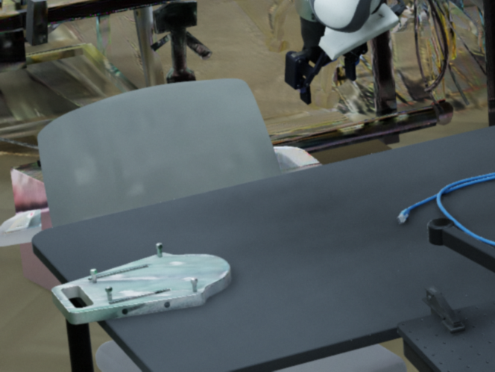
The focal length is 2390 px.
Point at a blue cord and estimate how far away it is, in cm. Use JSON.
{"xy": [443, 191], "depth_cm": 410.5}
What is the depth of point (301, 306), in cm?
372.3
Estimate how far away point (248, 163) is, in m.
4.557
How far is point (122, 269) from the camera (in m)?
3.854
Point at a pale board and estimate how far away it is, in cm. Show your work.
Location: (129, 290)
Edge pixels: (51, 294), (230, 266)
Span in the image = sqrt((230 - 51)^2 + (294 - 266)^2) = 181 px
Actual span ≈ 28.6 cm
Distance = focal length * actual span / span in the image = 2390 * 28.6 / 181 = 377.6 cm
